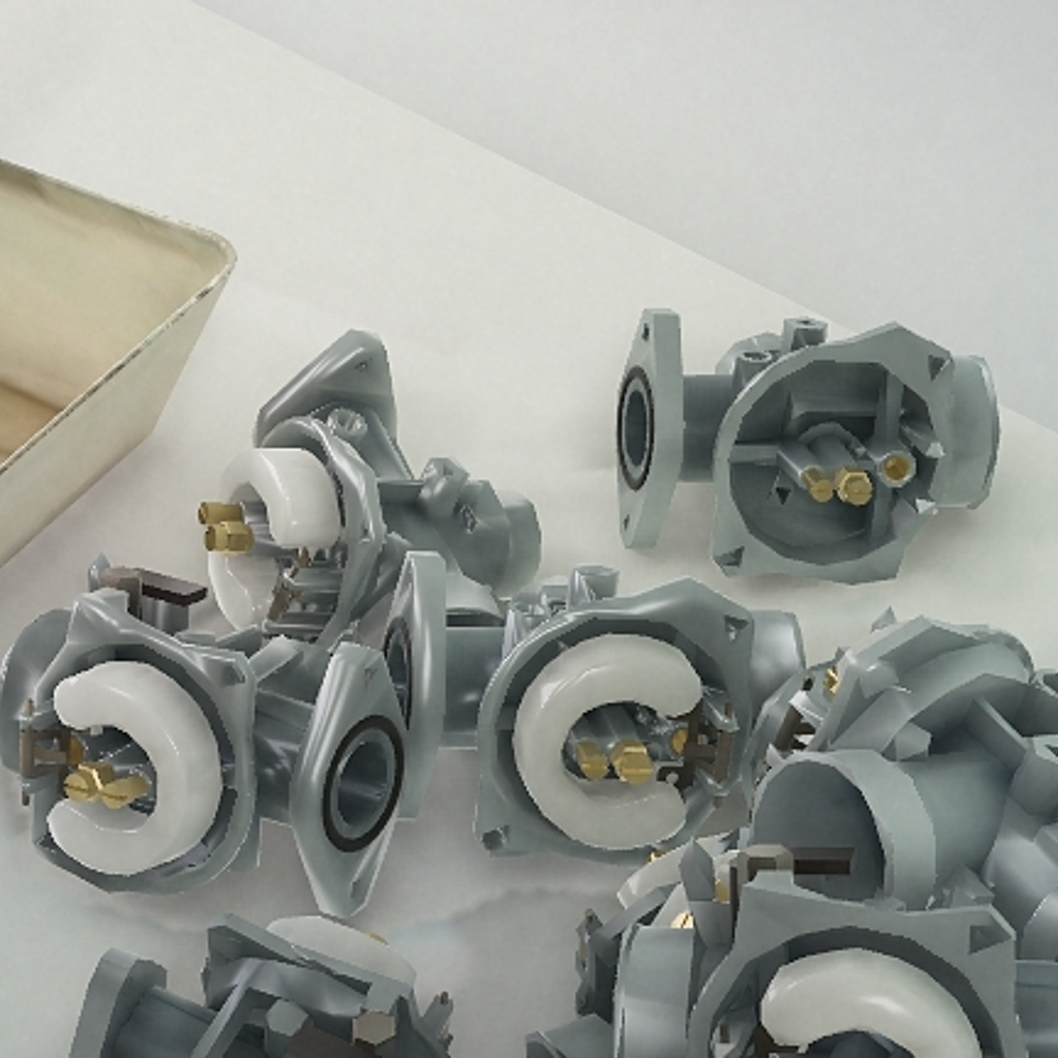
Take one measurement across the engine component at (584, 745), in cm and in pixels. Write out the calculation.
Real size ≈ 5.9 cm
Endpoints: (575, 857), (601, 563)
Size in pixels = √((601 - 575)² + (857 - 563)²) = 295 px
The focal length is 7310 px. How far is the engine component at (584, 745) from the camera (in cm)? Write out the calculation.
Depth = focal length · real size / size in pixels = 7310 · 5.9 / 295 = 146.2 cm
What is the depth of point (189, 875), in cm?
142.0
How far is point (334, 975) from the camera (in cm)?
133.8
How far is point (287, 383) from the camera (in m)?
1.50
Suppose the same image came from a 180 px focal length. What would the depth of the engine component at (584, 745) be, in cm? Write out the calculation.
Depth = focal length · real size / size in pixels = 180 · 5.9 / 295 = 3.6 cm
